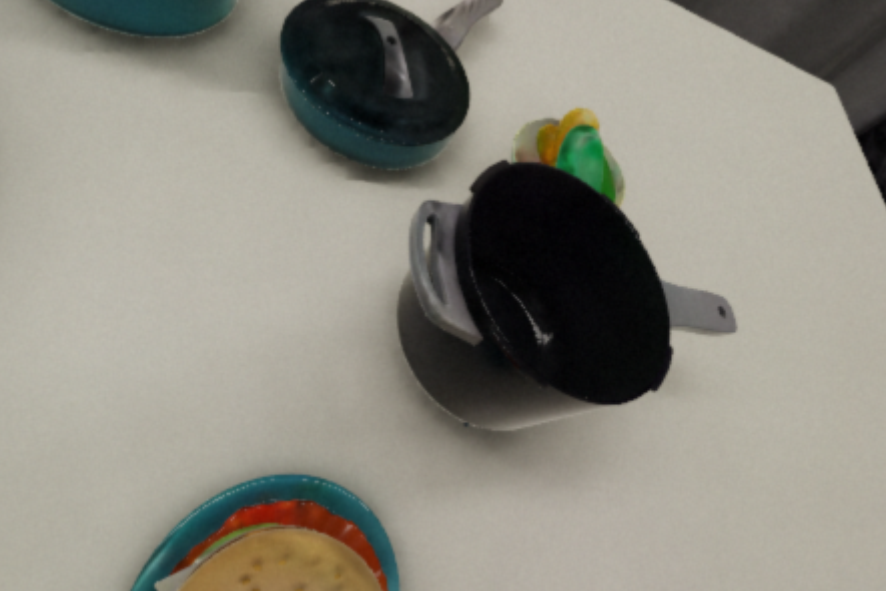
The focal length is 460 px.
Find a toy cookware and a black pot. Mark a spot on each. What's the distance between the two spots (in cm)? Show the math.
Toy cookware: at (381, 85), depth ≈ 25.8 cm
Black pot: at (522, 345), depth ≈ 27.3 cm
Difference in the image plane ≈ 16.7 cm
Depth difference = 27.3 − 25.8 = 1.5 cm
Straight-line distance = √(difference in the image plane² + depth difference²) = √(16.7² + 1.5²) = 16.8 cm
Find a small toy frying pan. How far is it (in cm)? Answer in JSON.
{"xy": [369, 151], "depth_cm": 26.1}
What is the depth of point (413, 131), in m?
0.262
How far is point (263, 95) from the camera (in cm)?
26.8
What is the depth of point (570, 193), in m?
0.232
